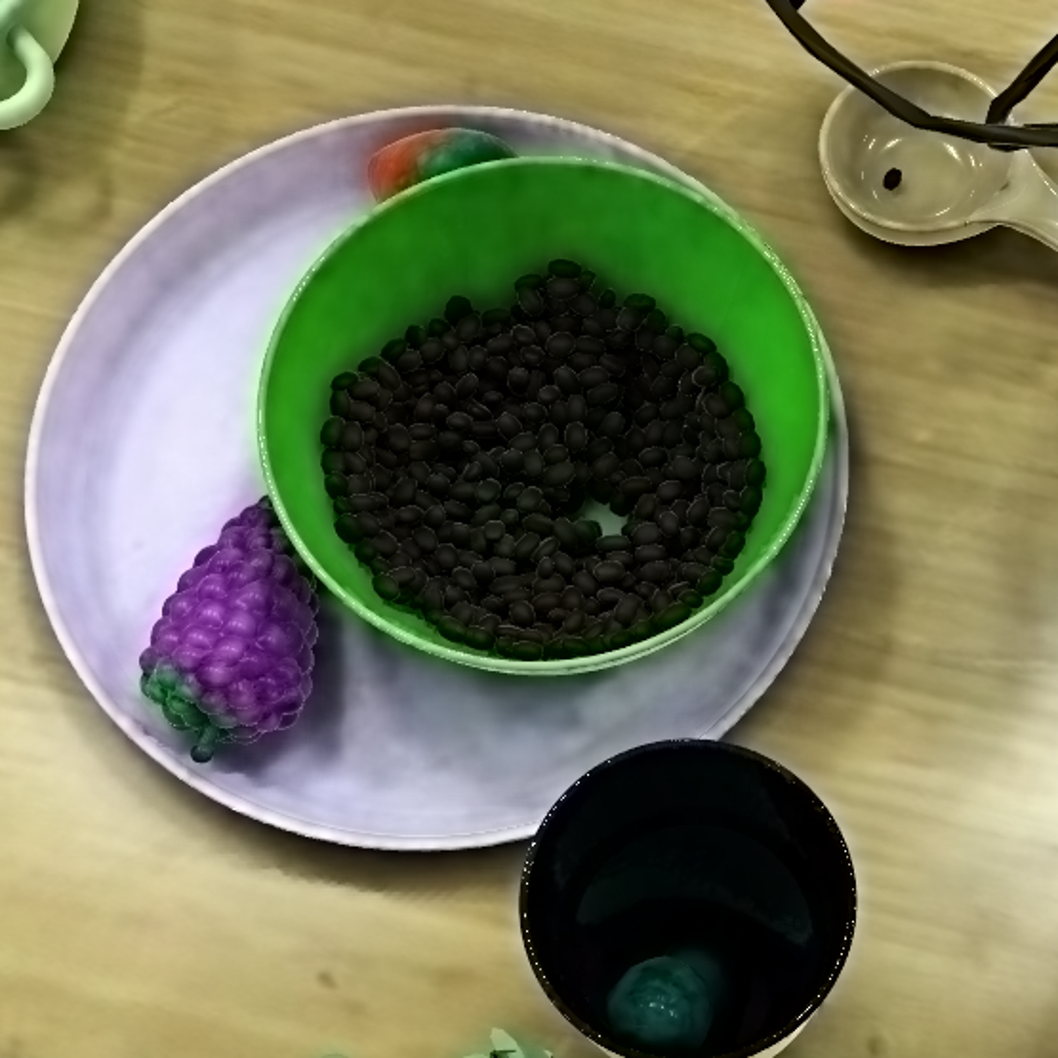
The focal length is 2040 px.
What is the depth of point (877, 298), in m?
0.663
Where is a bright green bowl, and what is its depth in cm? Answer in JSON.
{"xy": [494, 357], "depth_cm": 62.5}
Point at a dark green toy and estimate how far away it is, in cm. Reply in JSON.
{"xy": [715, 963], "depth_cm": 53.3}
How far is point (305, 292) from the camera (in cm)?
57.9
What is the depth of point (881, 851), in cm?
60.5
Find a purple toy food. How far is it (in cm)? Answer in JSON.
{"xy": [241, 605], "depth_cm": 57.7}
